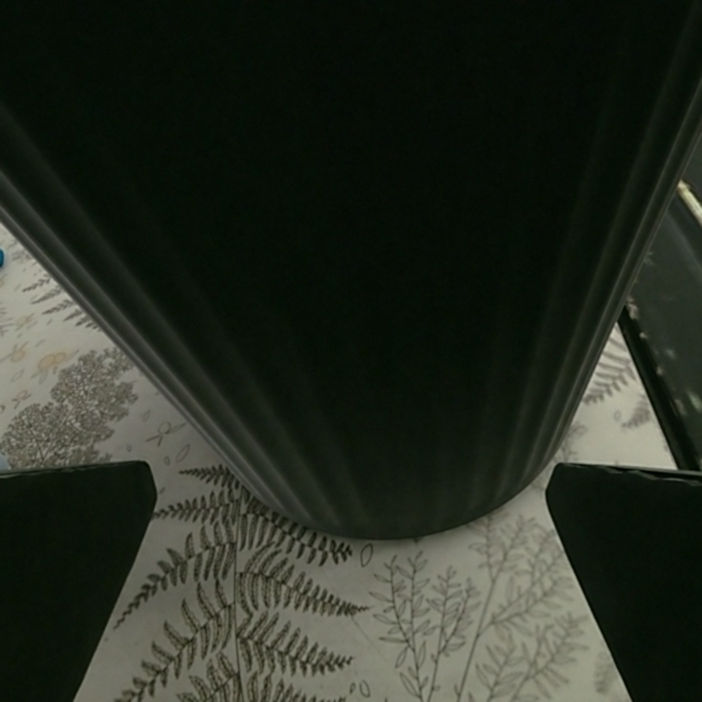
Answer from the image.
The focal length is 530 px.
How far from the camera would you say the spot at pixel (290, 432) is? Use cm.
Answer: 14.4 centimetres
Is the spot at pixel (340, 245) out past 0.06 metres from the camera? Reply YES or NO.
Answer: YES
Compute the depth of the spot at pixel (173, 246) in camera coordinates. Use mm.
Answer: 90 millimetres
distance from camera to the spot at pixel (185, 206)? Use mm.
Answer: 82 millimetres
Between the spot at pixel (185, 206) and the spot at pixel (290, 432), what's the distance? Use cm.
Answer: 7.7 centimetres
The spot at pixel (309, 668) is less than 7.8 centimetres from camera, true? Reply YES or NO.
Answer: NO
